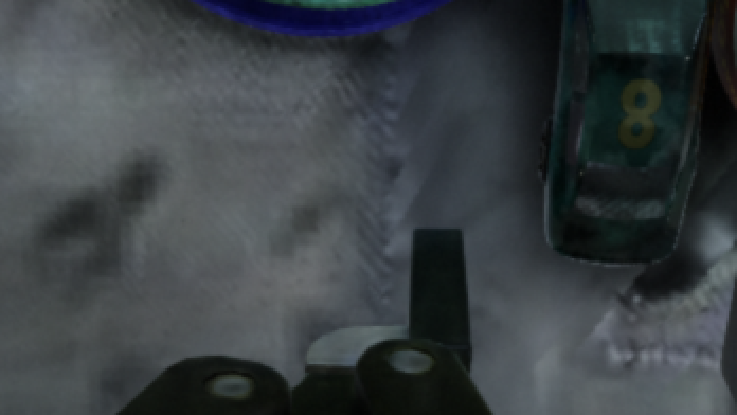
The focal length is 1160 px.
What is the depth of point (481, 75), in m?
0.211
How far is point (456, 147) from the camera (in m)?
0.215
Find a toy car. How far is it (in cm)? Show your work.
Position in the image: (623, 134)
Endpoints: (555, 101), (700, 120)
Span in the image = √((700 - 555)² + (120 - 101)²) = 146 px
Physical span ≈ 2.5 cm
Depth = focal length · physical span / span in the image = 1160 · 2.5 / 146 = 19.9 cm
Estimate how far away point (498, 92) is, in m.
0.212
